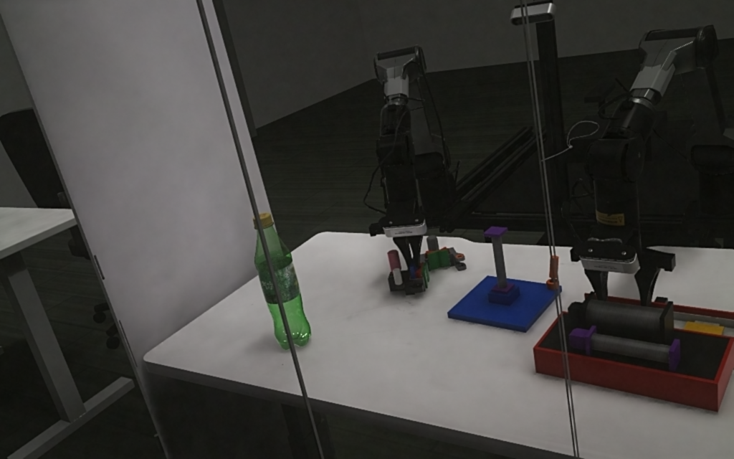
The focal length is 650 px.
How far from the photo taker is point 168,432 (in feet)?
4.17

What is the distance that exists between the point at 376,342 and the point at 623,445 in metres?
0.44

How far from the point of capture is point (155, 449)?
2.20 m

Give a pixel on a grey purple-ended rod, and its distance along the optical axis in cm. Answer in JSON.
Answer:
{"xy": [664, 353], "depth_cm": 80.9}

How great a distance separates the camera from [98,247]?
3.736 feet

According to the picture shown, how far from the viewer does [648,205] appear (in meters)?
1.44

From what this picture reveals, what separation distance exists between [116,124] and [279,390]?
1.875 ft

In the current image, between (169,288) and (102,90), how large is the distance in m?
0.40

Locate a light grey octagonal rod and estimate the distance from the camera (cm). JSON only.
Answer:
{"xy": [400, 282], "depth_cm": 121.6}

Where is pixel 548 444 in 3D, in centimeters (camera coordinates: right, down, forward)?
(22.2, 26.2, 79.2)

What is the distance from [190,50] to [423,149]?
552 mm

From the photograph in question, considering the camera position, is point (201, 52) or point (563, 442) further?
point (201, 52)

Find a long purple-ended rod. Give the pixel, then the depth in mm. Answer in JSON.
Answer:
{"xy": [499, 233], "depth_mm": 1064}

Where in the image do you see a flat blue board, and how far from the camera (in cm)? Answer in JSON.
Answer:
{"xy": [510, 308], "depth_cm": 109.0}

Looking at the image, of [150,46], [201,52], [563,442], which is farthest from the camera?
[201,52]

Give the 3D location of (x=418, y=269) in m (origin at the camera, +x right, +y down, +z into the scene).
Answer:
(0.102, 0.078, 1.267)

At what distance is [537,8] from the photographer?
4.113 feet

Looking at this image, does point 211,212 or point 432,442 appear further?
point 432,442

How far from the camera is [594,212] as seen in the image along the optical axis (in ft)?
4.78

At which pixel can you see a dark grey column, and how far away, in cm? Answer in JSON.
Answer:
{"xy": [624, 321], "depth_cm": 87.8}

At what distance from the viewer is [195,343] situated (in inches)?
48.13

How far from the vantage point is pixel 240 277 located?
58.08 inches
